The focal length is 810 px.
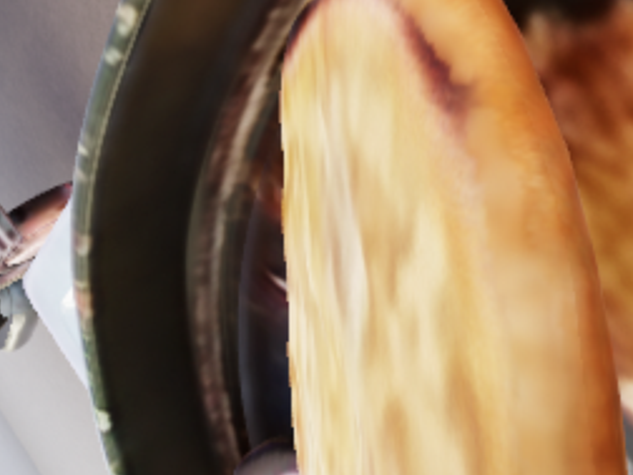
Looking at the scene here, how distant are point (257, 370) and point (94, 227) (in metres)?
0.10

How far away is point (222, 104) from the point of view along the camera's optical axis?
243 mm

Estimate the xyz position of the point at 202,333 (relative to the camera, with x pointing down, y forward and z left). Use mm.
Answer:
(38, 321, 44)

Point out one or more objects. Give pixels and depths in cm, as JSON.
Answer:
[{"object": "golden pancake", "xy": [440, 119], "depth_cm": 10.2}]

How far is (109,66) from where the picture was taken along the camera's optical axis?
20.4 centimetres

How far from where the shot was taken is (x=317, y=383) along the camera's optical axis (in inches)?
7.81

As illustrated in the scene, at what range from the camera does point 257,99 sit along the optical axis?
24.8 cm

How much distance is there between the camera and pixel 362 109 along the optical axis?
0.14 metres

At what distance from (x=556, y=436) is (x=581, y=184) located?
11.4cm

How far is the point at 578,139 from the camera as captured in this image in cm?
18.2

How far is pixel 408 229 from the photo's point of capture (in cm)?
11.5

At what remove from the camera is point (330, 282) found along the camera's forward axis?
175mm

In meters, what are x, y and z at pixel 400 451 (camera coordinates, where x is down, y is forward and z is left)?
(0.034, 0.127, -0.013)

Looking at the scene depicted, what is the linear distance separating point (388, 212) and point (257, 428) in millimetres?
235

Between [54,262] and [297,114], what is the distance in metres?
0.36
